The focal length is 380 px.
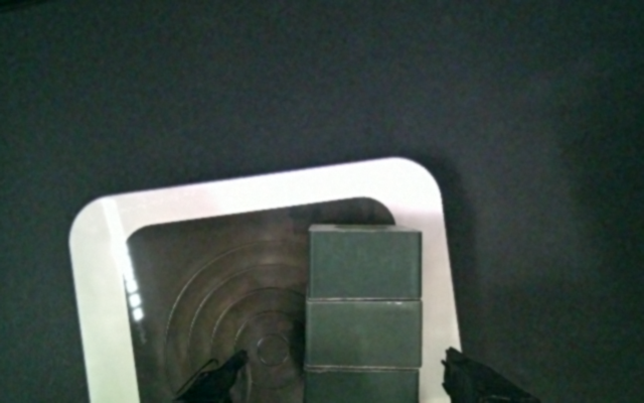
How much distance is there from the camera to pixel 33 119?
0.190m

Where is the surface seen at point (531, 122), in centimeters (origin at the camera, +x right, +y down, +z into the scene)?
(10.4, -3.9, 18.9)

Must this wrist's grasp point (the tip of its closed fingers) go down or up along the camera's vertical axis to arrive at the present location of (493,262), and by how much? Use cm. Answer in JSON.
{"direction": "up", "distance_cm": 2.3}

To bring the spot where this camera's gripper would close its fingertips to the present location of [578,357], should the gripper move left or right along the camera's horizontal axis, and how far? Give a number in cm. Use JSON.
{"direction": "right", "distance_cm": 11.9}

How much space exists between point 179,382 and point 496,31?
21.7 cm

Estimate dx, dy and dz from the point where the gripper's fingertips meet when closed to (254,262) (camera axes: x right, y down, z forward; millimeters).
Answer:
(-36, -28, 26)

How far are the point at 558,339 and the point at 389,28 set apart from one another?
0.577ft

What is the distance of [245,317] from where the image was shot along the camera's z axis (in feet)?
0.510

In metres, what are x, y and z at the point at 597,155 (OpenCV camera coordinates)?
(0.137, -0.023, 0.189)

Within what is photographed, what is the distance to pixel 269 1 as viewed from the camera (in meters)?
0.189

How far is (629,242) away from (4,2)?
329 millimetres

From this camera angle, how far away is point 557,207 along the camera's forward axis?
0.189 m

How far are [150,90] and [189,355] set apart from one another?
0.127 m

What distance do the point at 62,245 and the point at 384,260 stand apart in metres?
0.166

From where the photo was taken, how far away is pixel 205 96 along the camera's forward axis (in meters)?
0.190

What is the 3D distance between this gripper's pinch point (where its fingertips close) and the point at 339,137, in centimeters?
10.4

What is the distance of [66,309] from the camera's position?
0.190 meters

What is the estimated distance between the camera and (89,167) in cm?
19.0

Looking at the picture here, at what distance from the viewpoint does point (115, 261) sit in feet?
0.511

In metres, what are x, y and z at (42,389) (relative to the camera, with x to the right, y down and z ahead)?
(-0.140, 0.094, 0.190)

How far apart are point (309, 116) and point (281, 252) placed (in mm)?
73

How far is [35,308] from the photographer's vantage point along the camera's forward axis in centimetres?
19.0
